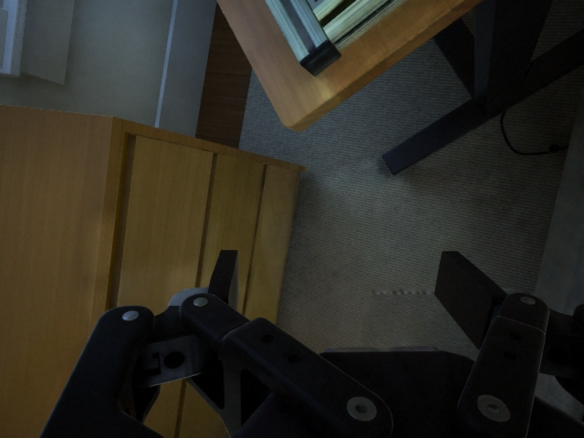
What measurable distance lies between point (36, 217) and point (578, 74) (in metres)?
1.287

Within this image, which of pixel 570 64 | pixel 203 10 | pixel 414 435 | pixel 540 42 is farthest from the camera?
pixel 203 10

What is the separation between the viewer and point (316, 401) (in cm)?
7.2

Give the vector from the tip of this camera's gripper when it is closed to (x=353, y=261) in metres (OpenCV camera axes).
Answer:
(0.183, 0.122, 1.066)

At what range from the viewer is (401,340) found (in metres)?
1.176

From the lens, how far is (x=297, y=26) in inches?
15.97

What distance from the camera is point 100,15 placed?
3.502 feet

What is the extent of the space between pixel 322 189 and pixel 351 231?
6.82 inches

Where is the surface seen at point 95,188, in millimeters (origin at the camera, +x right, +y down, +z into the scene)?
(-302, -47, 580)

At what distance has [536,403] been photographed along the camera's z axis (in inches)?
3.22

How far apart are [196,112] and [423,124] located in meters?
0.855

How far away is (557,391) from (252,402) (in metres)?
0.722

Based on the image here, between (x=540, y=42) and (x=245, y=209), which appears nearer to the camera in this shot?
(x=245, y=209)

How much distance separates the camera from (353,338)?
123.8 centimetres

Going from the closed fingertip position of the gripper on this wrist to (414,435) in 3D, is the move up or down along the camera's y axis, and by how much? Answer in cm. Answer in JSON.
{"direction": "down", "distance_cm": 2.4}

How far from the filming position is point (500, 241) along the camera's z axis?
1063 millimetres

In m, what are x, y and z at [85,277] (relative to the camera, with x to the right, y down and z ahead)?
(-0.326, 0.093, 0.595)

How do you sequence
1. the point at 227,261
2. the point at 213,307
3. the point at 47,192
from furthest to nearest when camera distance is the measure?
the point at 47,192, the point at 227,261, the point at 213,307

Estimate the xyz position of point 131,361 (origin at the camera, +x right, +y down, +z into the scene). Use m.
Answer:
(-0.038, 0.034, 0.089)

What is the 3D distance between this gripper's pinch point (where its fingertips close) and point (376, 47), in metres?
0.311

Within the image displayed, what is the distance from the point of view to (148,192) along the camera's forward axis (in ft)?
2.134

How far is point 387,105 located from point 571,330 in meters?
1.163

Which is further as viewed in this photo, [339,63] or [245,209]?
[245,209]

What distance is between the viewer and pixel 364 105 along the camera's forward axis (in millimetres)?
1216

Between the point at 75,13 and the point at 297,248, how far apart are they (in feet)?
3.078

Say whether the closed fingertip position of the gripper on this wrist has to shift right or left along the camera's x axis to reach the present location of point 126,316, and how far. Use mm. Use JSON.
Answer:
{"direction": "left", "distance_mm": 64}

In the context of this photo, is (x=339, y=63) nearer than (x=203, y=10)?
Yes
